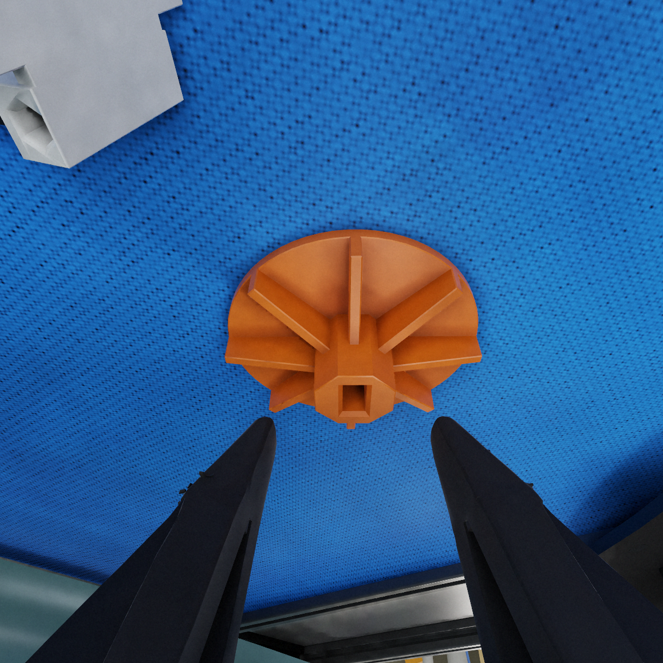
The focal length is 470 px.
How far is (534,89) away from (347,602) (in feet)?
1.004

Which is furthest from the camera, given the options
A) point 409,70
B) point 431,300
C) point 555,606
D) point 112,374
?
point 112,374

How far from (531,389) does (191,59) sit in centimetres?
14.7

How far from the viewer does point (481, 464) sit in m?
0.103

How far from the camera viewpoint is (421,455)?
8.02 inches

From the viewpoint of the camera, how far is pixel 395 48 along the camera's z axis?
9.1 cm

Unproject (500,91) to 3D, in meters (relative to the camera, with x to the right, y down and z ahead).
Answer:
(0.035, -0.050, 0.096)

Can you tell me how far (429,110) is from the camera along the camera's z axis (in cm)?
9.9

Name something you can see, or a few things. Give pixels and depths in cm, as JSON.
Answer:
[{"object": "impeller", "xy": [322, 319], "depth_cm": 13.5}]

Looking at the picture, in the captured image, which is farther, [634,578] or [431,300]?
[634,578]

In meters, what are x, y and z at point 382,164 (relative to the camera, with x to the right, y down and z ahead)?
(0.012, -0.039, 0.108)

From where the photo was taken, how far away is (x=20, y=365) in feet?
0.529

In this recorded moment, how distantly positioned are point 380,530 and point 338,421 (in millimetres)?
154

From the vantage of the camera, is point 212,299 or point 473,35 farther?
point 212,299

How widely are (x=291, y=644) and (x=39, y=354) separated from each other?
1.450ft

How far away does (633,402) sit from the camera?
0.574 ft

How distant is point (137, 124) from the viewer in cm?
8.2

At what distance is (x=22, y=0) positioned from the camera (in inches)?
2.37
